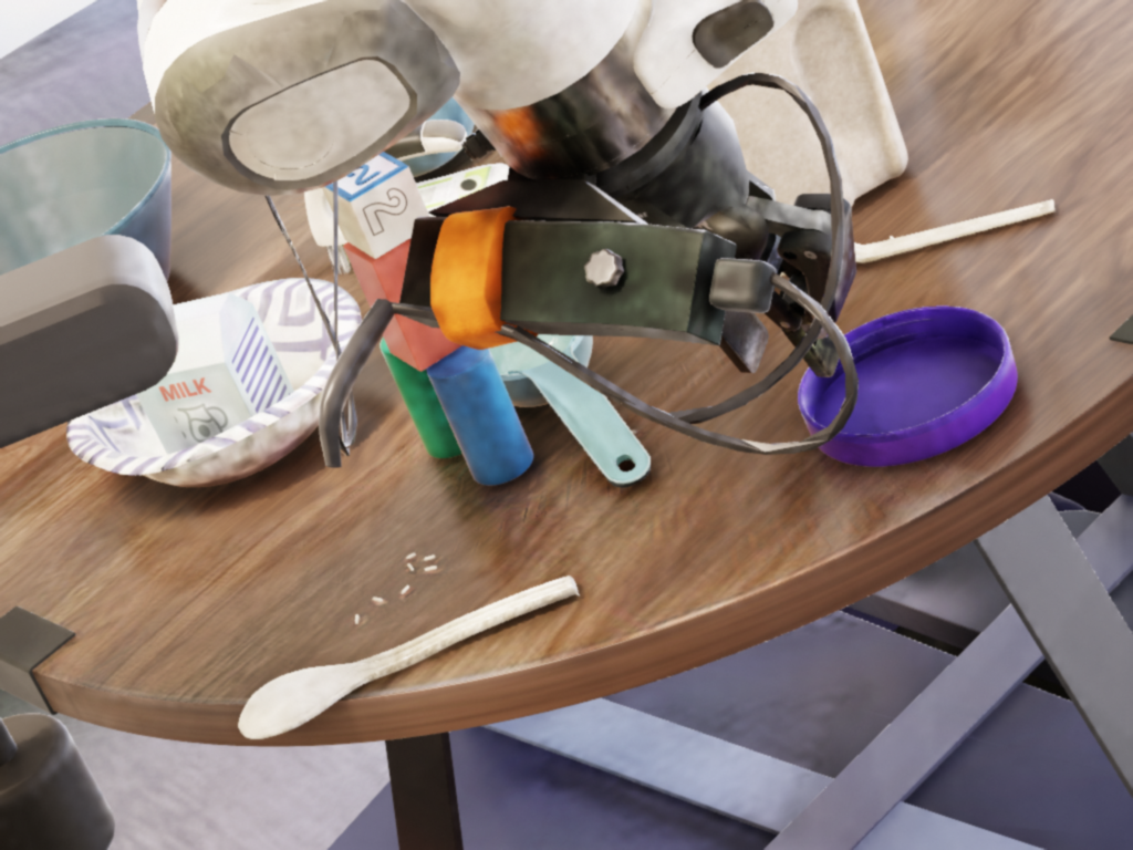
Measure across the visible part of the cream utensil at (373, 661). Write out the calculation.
Real size ≈ 14.0 cm
Edge pixels: (237, 725), (543, 583)
Apparent size = sqrt((543 - 237)^2 + (725 - 583)^2) = 337 px
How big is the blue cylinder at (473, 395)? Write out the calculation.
Real size ≈ 6.3 cm
Edge pixels: (453, 350), (510, 480)
Apparent size = sqrt((510 - 453)^2 + (480 - 350)^2) = 142 px
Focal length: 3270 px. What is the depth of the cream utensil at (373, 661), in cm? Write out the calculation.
Distance from the camera = focal length * real size / apparent size = 3270 * 14.0 / 337 = 135.8 cm
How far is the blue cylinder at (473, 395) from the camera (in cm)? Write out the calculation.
Distance from the camera = focal length * real size / apparent size = 3270 * 6.3 / 142 = 145.1 cm
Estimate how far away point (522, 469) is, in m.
1.448
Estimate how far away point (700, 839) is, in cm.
189.4
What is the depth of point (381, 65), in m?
1.173
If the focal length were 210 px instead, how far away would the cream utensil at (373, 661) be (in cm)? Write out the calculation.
Distance from the camera = focal length * real size / apparent size = 210 * 14.0 / 337 = 8.7 cm
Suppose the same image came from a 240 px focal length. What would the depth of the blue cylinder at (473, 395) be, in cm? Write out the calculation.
Distance from the camera = focal length * real size / apparent size = 240 * 6.3 / 142 = 10.6 cm
